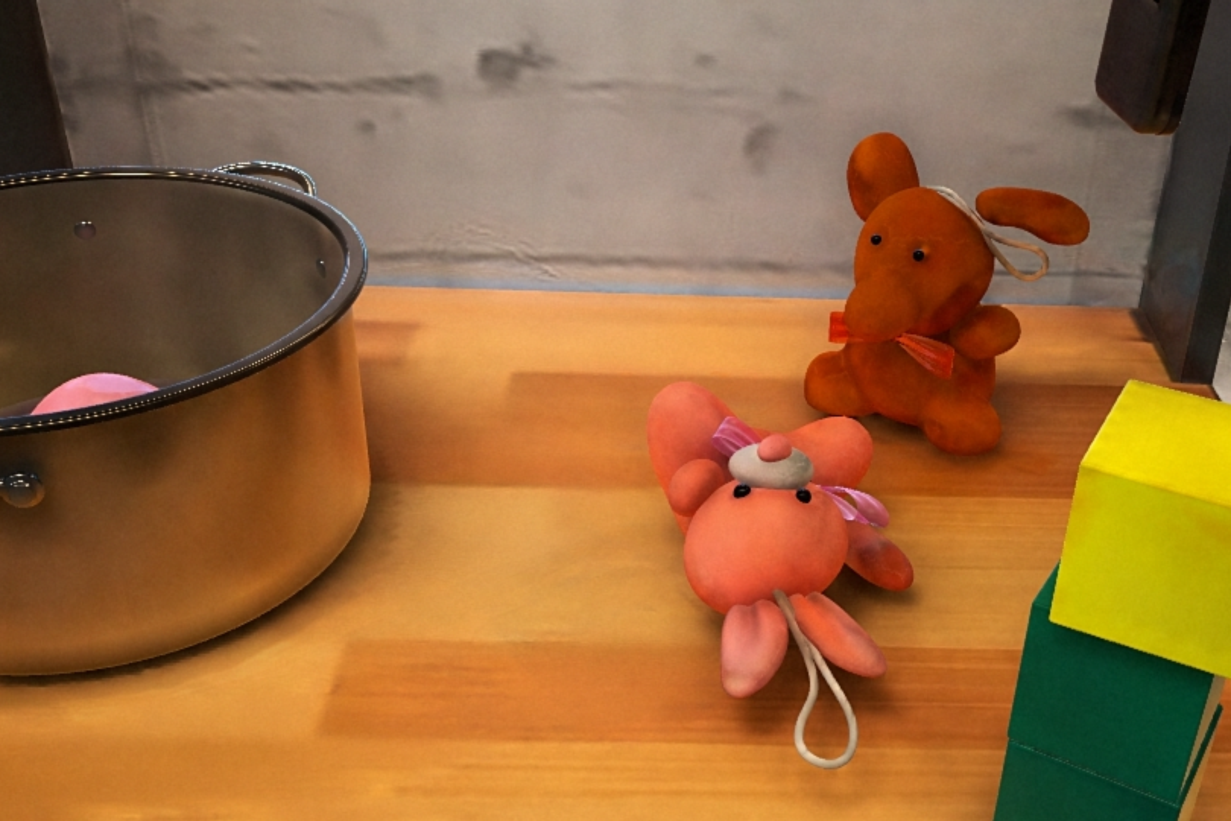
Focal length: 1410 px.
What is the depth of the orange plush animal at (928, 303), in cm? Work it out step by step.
Real span ≈ 5.9 cm
Edges: (887, 417), (966, 203)
Span in pixels = sqrt((966 - 887)^2 + (417 - 203)^2) = 228 px
Depth = focal length * real span / span in pixels = 1410 * 5.9 / 228 = 36.5 cm
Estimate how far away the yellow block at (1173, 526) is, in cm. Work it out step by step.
Real span ≈ 4.0 cm
Edges: (1136, 649), (1212, 400)
Span in pixels = sqrt((1212 - 1136)^2 + (649 - 400)^2) = 260 px
Depth = focal length * real span / span in pixels = 1410 * 4.0 / 260 = 21.7 cm
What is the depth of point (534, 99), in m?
0.412
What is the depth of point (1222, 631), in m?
0.203
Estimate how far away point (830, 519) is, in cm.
29.1
